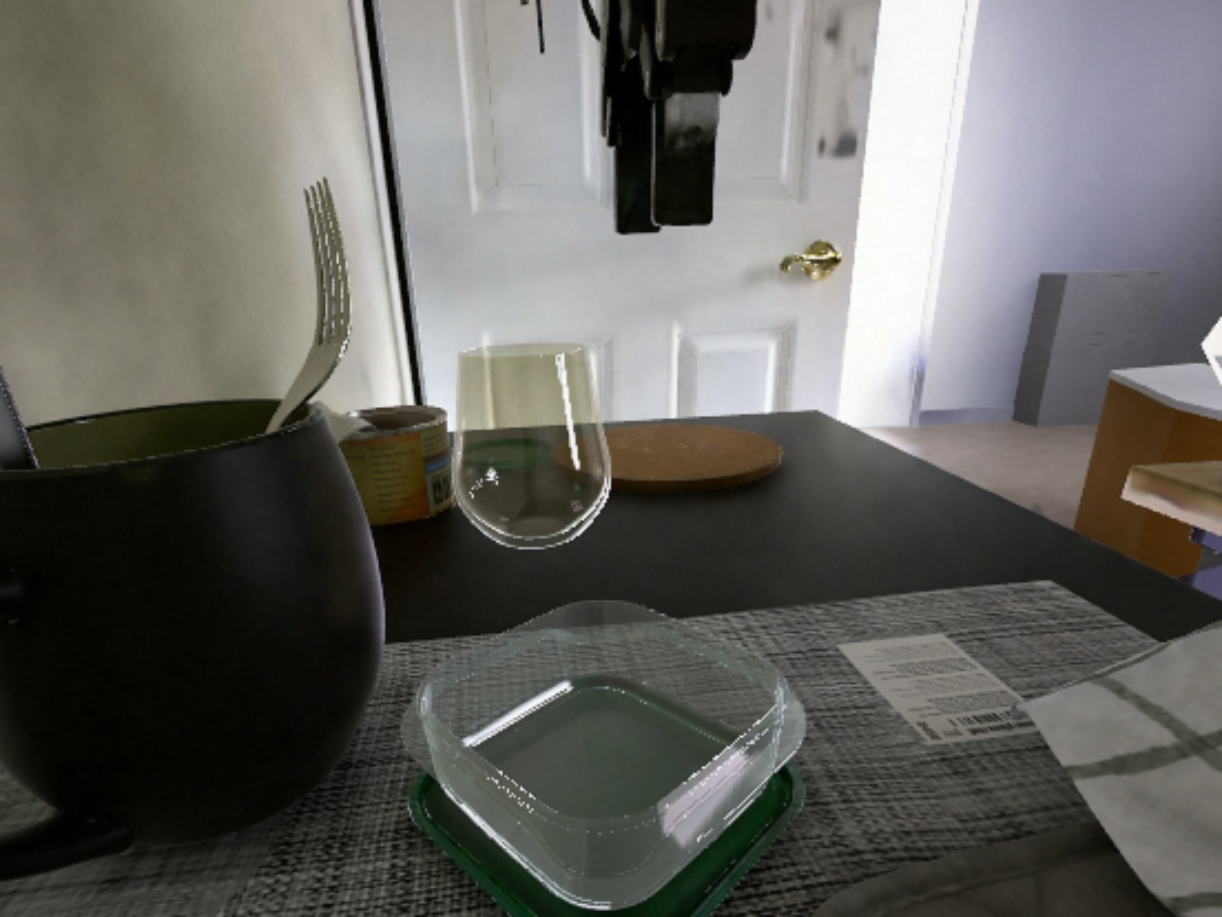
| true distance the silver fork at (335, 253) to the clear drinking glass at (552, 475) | 16.3 cm |
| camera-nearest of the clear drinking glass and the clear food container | The clear food container |
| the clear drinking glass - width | 8.2 cm |
